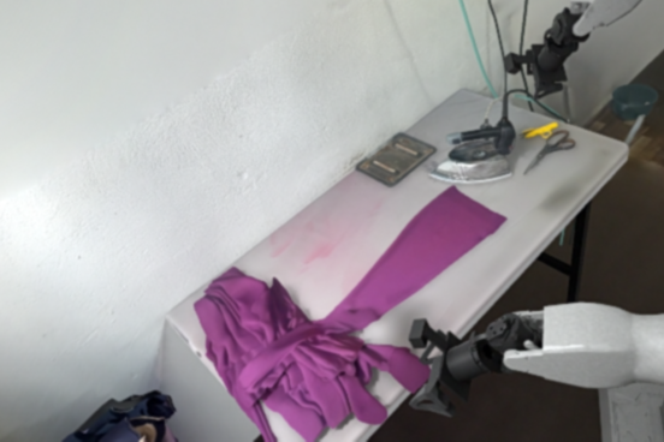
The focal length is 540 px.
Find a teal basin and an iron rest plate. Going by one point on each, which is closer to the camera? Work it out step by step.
Teal basin: at (629, 102), depth ≈ 280.4 cm
Iron rest plate: at (408, 149), depth ≈ 165.8 cm
Compare the depths: 165.8 < 280.4
Answer: iron rest plate
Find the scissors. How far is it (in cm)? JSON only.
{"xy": [556, 148], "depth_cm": 154.0}
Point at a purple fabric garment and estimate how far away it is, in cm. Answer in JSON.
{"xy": [297, 402], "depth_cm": 108.5}
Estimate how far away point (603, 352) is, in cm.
72.9
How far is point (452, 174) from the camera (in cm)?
153.1
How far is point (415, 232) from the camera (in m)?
1.408
